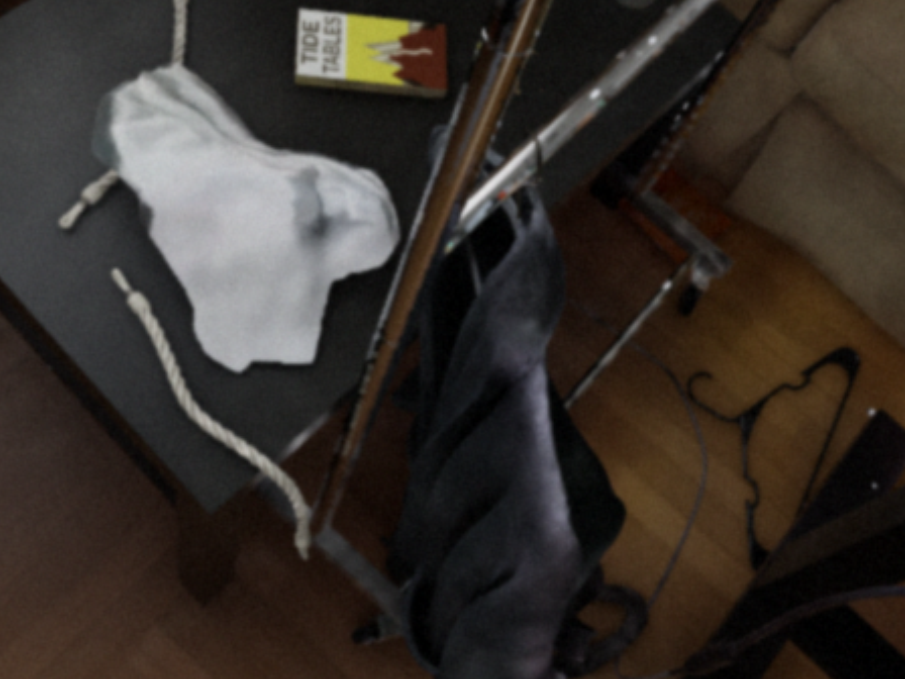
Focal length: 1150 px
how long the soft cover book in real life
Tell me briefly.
Best guess, 17 cm.
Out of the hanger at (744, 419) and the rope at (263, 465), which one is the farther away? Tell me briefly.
The hanger sits farther back.
